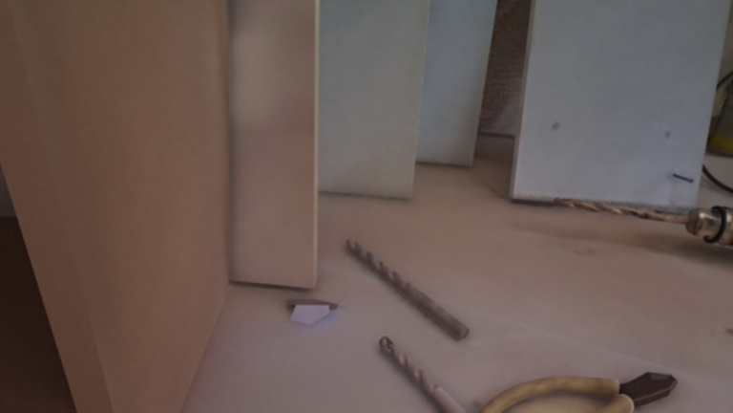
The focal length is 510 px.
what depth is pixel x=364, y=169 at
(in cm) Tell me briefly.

It's 61.0 cm away.

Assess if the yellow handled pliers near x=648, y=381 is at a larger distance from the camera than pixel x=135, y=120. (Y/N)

Y.

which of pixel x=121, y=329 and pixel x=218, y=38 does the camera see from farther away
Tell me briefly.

Pixel x=218, y=38, by depth.

